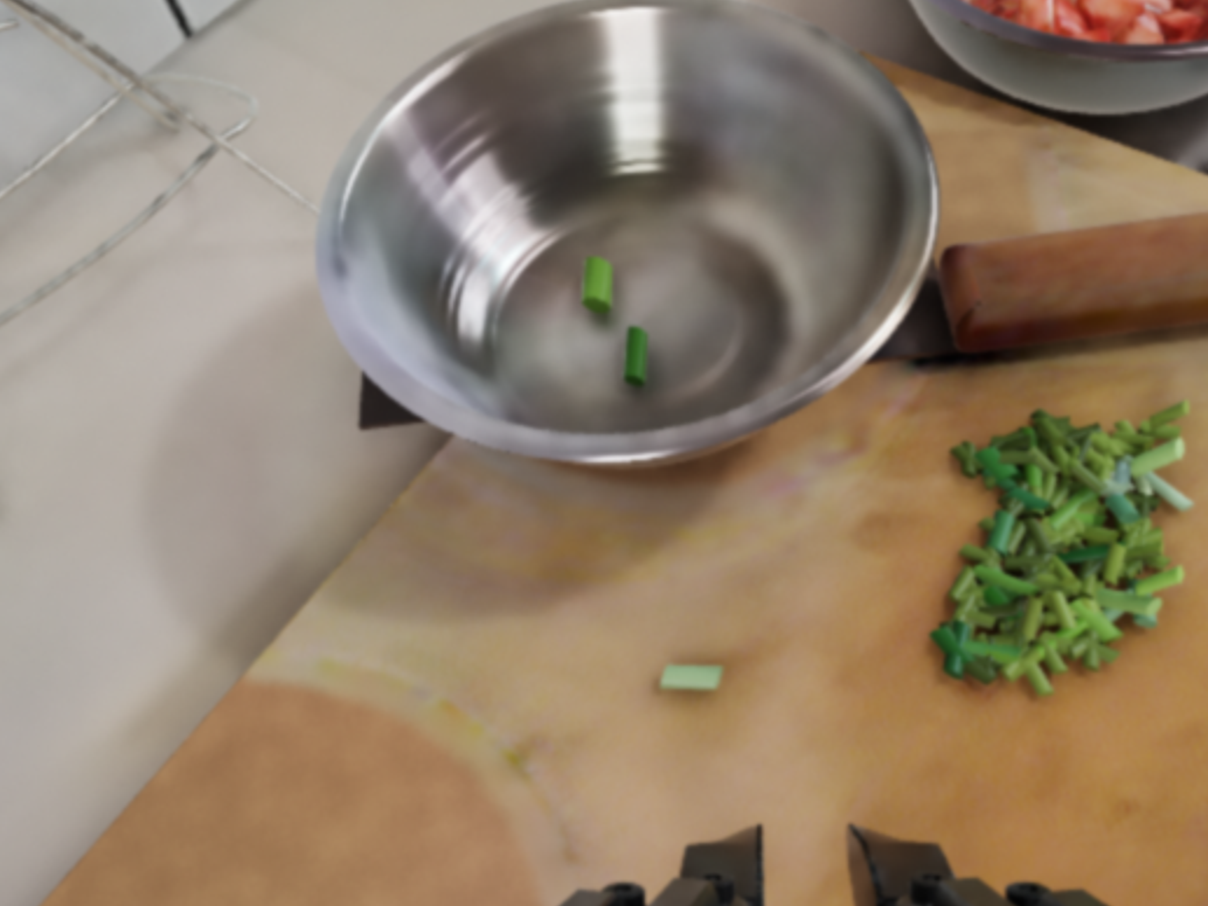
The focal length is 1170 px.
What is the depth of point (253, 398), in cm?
40.1
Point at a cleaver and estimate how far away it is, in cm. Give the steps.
Pixel: (963, 286)
Edges: (1096, 226), (1110, 333)
Size in the image = √((1110 - 1096)² + (333 - 226)²) = 108 px
Real size ≈ 3.2 cm
Distance from the camera = focal length · real size / size in the image = 1170 · 3.2 / 108 = 34.7 cm
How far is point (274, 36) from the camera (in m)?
0.489
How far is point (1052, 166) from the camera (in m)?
0.381
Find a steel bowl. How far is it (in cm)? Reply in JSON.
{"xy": [760, 138], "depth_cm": 36.2}
